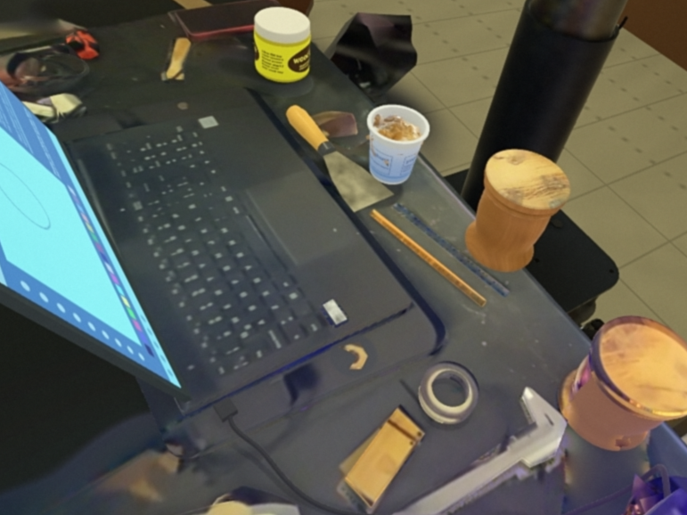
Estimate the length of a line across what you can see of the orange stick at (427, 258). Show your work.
Actual size ~ 17.2 cm
Endpoints: (370, 211), (484, 304)
Apparent size = sqrt((484 - 370)**2 + (304 - 211)**2) = 147 px
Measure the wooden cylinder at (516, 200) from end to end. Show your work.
Actual size ~ 13.8 cm
Endpoints: (484, 266), (540, 155)
Apparent size = sqrt((540 - 484)**2 + (266 - 155)**2) = 124 px
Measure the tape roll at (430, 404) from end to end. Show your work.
Actual size ~ 5.7 cm
Endpoints: (434, 420), (462, 365)
Apparent size = sqrt((462 - 434)**2 + (420 - 365)**2) = 62 px
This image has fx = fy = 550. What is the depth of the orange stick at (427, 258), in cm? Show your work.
Depth = focal length * actual size / apparent size = 550 * 17.2 / 147 = 64.4 cm
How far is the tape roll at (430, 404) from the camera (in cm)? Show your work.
Depth = focal length * actual size / apparent size = 550 * 5.7 / 62 = 50.6 cm
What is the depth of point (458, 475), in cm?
45.8
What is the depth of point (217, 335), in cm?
48.6
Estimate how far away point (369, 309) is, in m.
0.528
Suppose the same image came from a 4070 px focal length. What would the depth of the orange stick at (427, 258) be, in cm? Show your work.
Depth = focal length * actual size / apparent size = 4070 * 17.2 / 147 = 476.2 cm
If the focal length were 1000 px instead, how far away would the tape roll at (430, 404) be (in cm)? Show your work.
Depth = focal length * actual size / apparent size = 1000 * 5.7 / 62 = 91.9 cm
